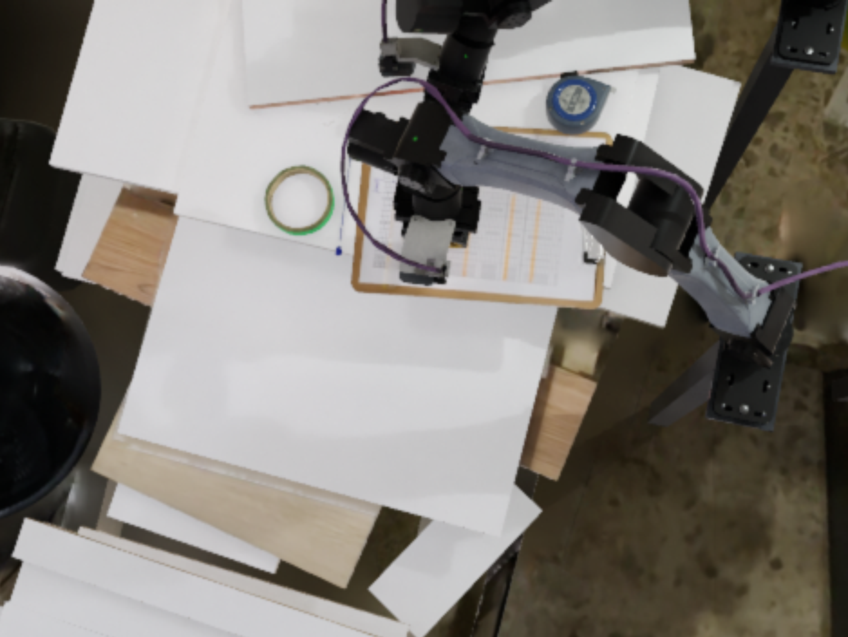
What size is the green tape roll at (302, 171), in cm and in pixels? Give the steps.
Actual size ≈ 9.1 cm
Edge pixels: (264, 199), (334, 199)
Size in the image = 334 - 264 = 70 px
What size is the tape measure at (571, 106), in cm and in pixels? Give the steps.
Actual size ≈ 7.6 cm
Edge pixels: (558, 130), (590, 77)
Size in the image = sqrt((590 - 558)^2 + (130 - 77)^2) = 62 px
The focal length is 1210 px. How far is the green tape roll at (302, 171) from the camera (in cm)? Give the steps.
Distance from the camera = focal length * actual size / size in the image = 1210 * 9.1 / 70 = 157.3 cm
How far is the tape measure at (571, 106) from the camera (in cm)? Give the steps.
Distance from the camera = focal length * actual size / size in the image = 1210 * 7.6 / 62 = 148.3 cm
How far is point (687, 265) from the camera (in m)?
1.19
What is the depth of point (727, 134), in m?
2.07
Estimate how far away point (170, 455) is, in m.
1.76
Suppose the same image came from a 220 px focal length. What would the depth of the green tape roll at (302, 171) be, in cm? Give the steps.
Distance from the camera = focal length * actual size / size in the image = 220 * 9.1 / 70 = 28.6 cm
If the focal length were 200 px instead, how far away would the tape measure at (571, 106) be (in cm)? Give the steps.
Distance from the camera = focal length * actual size / size in the image = 200 * 7.6 / 62 = 24.5 cm
